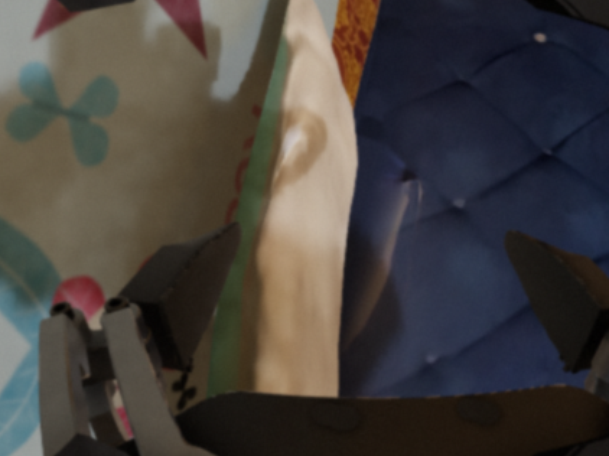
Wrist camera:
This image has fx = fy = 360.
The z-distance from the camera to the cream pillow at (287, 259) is 20 cm.
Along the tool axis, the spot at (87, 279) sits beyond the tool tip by 4 cm.
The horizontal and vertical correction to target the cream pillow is 4 cm to the left and 5 cm down.
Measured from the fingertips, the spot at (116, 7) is 22 cm away.
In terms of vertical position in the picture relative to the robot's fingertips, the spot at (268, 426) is further down.
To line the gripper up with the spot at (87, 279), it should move 18 cm to the left and 6 cm down.
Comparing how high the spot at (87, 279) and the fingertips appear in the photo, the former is lower.
